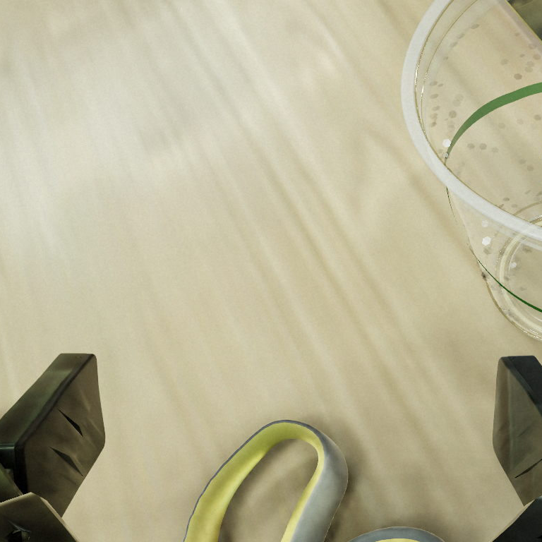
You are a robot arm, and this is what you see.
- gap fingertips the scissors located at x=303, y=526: 0.088 m
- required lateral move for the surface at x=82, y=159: Left
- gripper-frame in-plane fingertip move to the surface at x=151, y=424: Left: 0.058 m, down: 0.067 m
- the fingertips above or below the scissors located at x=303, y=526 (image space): Above
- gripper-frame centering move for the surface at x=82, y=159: Left: 0.104 m, up: 0.014 m
